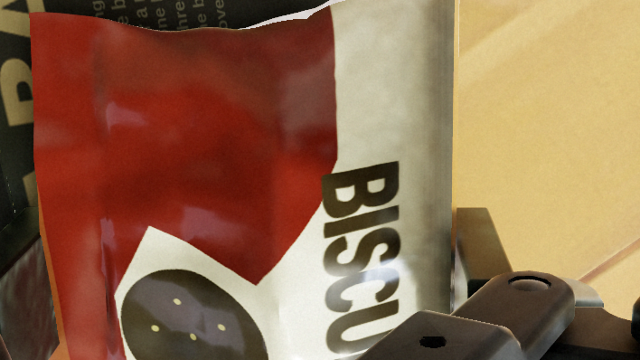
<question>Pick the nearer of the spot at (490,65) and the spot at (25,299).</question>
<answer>the spot at (25,299)</answer>
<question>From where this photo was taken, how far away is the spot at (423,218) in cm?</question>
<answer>15.7 cm</answer>
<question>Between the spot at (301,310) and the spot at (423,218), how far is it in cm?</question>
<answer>2.4 cm</answer>
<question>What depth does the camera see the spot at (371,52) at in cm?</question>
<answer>14.4 cm</answer>
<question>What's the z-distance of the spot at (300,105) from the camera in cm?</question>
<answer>14.2 cm</answer>
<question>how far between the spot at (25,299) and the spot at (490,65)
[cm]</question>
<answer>15.2 cm</answer>
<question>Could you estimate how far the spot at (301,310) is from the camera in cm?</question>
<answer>15.2 cm</answer>
